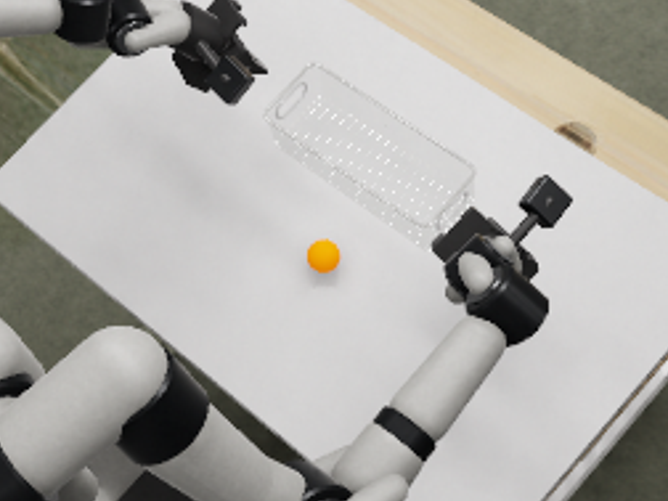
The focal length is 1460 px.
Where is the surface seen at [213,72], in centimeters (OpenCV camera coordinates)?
(-13.5, -19.9, 163.9)

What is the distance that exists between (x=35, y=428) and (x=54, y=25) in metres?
0.559

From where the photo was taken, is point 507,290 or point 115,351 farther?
point 507,290

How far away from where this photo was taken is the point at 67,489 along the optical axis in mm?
1493

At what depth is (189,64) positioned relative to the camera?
170.6 cm

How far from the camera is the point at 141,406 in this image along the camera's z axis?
1.192 metres

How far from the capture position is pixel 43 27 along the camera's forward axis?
61.94 inches

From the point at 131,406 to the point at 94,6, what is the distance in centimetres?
55.7

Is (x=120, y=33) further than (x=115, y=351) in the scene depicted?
Yes

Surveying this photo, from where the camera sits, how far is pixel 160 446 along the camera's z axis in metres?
1.215

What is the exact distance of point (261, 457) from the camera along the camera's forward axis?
1.309m

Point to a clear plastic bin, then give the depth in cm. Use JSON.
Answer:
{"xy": [348, 128], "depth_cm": 183.4}

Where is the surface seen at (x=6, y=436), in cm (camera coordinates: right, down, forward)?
(-27.0, 15.3, 118.9)

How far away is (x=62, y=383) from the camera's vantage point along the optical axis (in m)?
1.188

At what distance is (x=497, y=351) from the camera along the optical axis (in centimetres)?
141.8

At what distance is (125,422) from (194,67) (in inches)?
24.23

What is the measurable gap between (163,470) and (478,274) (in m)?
0.375

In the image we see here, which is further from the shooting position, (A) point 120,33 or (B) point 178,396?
(A) point 120,33
